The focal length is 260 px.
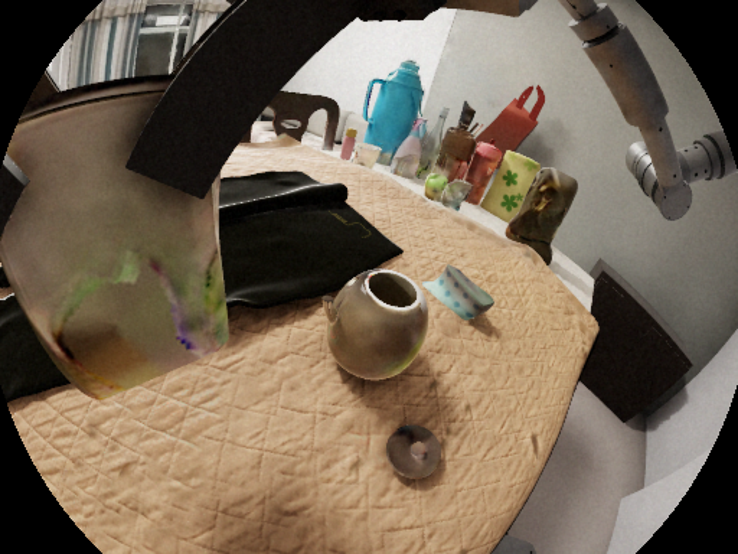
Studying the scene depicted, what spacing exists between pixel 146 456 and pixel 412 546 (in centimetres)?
19.9

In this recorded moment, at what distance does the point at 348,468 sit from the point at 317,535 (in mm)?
57

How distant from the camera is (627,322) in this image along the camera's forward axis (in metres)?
1.035

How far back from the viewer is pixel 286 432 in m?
0.165

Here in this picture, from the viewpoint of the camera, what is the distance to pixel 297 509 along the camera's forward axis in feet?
0.400

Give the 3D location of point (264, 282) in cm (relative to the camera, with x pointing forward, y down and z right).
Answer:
(27.5, 0.6, -11.5)

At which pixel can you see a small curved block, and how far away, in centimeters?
[467, 293], 31.3 centimeters

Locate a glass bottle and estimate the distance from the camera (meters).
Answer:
(425, 159), 0.798 meters

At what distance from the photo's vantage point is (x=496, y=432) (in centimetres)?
20.3

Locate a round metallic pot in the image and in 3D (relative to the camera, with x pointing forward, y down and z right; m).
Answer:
(365, 328), at (0.184, 0.036, -0.003)

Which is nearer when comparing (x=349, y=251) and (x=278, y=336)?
(x=278, y=336)

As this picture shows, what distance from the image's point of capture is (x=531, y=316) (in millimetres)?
354

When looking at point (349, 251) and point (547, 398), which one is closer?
point (547, 398)

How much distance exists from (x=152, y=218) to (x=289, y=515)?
183 mm

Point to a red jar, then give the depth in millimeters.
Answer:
(477,173), 723 millimeters

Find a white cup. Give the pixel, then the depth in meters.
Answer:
[362,152], 0.661 meters

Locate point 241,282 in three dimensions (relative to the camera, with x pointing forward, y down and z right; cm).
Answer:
(26.5, 0.5, -13.9)

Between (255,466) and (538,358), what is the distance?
34.8 cm

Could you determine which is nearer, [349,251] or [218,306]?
[218,306]

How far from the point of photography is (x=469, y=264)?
43.1 cm

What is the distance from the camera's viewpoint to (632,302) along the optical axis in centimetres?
100.9

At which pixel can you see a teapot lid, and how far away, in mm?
[424,450], 164 mm

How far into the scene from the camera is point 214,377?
18.1cm
